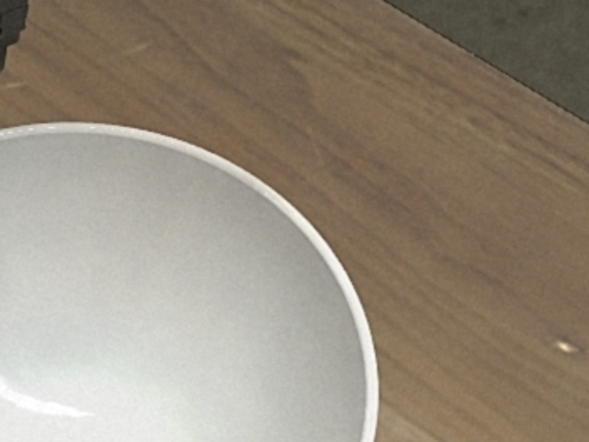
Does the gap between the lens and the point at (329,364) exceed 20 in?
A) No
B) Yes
B
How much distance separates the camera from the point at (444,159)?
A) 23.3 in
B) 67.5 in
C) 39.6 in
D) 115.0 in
C
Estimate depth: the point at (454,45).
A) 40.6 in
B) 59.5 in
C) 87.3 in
A
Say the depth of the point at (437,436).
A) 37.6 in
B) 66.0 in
A
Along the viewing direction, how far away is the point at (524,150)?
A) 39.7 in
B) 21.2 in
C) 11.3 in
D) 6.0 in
A
